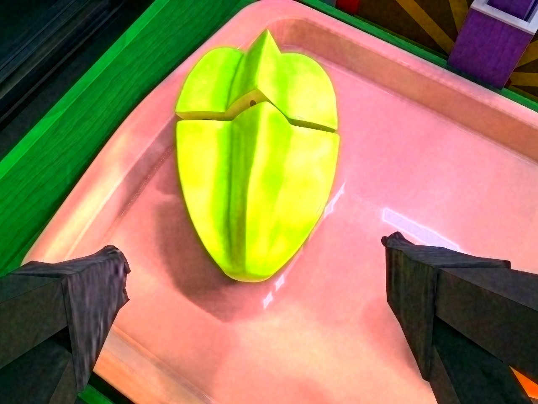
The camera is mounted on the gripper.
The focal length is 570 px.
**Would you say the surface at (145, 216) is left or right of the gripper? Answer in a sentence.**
For alignment with the surface at (145, 216), the direction of travel is left.

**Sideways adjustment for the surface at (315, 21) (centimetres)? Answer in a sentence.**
The sideways correction needed to align the end effector with the surface at (315, 21) is 2.0 centimetres to the right.

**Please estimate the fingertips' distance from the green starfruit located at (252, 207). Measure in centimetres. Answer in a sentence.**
From the fingertips, the distance to the green starfruit located at (252, 207) comes to 2.5 centimetres.

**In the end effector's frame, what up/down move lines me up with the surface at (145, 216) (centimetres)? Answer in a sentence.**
For the arm to point straight at the surface at (145, 216), its up/down shift in the gripper's frame is 1.9 centimetres down.

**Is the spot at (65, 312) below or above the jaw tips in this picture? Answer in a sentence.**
In the picture, the spot at (65, 312) is below the jaw tips.

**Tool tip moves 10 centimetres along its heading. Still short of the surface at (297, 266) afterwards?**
no

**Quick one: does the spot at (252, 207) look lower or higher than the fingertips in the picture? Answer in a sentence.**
The spot at (252, 207) is higher in the picture.

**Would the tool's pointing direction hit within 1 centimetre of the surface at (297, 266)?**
no

